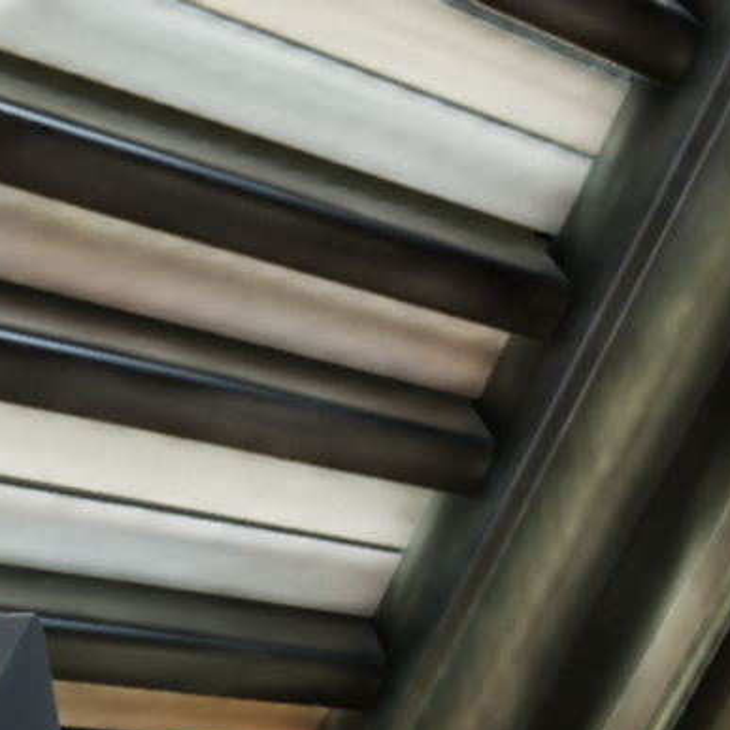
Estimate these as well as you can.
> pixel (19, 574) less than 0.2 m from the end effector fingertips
yes
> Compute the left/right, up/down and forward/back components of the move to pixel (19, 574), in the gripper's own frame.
left 0.080 m / down 0.046 m / forward 0.077 m
